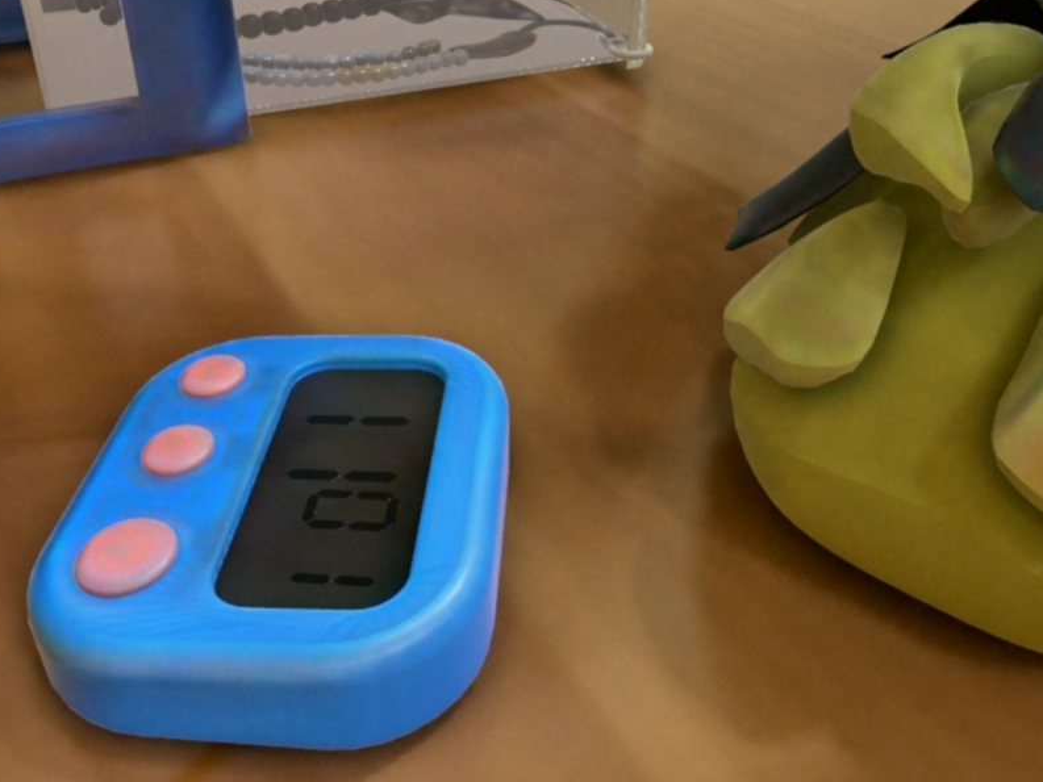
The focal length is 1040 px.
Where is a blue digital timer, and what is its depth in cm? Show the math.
Location: (255, 480)
Endpoints: (59, 519), (500, 552)
Size in pixels = sqrt((500 - 59)^2 + (552 - 519)^2) = 442 px
Actual size: about 6.0 cm
Depth = focal length * actual size / size in pixels = 1040 * 6.0 / 442 = 14.1 cm
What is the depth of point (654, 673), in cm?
13.5
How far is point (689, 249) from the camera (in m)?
0.228
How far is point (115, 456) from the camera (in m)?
0.152
